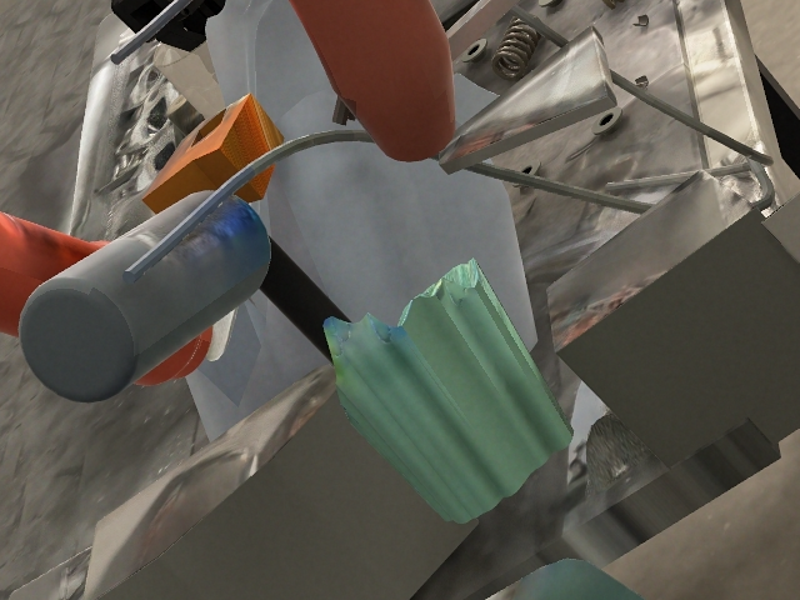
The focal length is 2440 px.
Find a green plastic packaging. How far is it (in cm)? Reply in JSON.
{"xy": [464, 374], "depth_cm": 116.9}
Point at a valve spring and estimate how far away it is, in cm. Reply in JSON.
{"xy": [525, 58], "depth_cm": 181.6}
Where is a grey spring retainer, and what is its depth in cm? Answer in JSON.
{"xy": [613, 120], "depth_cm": 163.4}
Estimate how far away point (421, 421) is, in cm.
115.6
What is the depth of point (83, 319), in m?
1.11
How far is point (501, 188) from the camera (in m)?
1.50
